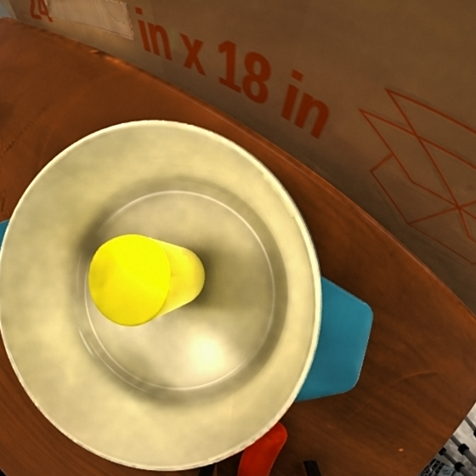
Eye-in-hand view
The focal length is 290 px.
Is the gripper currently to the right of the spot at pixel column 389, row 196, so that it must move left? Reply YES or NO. NO
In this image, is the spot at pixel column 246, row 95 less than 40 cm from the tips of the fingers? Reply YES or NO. YES
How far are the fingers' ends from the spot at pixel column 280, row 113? 21.0 cm
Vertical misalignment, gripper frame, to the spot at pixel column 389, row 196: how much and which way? 15.9 cm up
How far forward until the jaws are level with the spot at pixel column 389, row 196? 3.3 cm
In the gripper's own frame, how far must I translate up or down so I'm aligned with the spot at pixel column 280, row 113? 20.8 cm up
